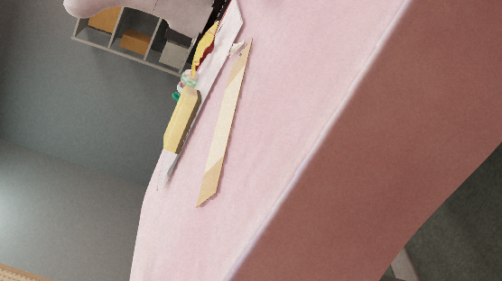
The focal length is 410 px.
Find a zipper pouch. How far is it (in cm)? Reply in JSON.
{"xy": [232, 20], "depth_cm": 67.0}
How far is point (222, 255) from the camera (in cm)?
34.1
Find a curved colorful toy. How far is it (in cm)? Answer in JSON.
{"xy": [209, 42], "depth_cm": 71.1}
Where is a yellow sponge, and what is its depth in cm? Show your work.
Location: (193, 97)
Edge pixels: (169, 151), (195, 88)
Span in the image = √((195 - 169)² + (151 - 88)²) = 68 px
True span ≈ 12.1 cm
Depth = focal length · true span / span in the image = 410 · 12.1 / 68 = 73.0 cm
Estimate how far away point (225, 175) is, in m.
0.41
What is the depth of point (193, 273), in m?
0.41
